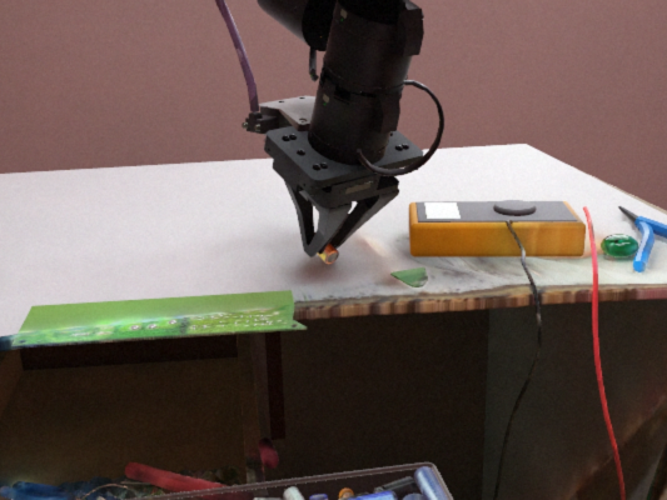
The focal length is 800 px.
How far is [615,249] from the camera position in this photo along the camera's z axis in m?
0.61

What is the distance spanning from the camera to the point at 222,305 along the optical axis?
546 mm

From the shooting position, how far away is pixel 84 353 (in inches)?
34.63

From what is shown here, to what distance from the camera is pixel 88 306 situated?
549 mm

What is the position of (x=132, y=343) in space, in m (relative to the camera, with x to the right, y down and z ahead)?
(-0.225, 0.104, 0.885)

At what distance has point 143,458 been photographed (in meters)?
0.72

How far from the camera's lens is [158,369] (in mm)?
881

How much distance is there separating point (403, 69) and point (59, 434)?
1.590 feet

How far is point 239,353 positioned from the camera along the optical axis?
0.82m

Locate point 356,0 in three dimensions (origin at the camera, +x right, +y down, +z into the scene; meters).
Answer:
(0.014, -0.156, 0.499)

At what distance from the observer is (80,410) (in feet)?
2.61

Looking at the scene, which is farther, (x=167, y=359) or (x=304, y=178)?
(x=167, y=359)

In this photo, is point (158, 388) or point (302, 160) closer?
point (302, 160)

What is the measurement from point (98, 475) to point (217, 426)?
12.4 cm

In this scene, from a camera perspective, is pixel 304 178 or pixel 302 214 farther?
pixel 302 214

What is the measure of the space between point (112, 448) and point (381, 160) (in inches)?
15.02

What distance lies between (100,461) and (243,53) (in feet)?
1.26
